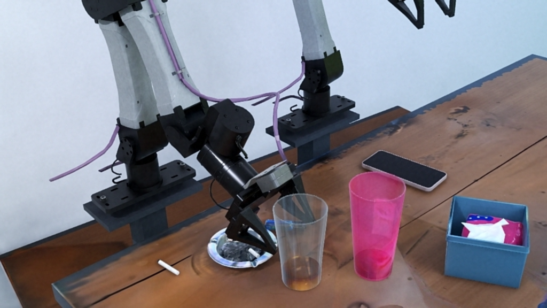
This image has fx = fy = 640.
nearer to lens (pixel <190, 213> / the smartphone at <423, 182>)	The smartphone at <423, 182>.
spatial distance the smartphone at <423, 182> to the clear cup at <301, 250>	39.9 centimeters.
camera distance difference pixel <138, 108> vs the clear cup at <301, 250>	15.7 centimeters.
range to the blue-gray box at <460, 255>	99.9 centimeters.
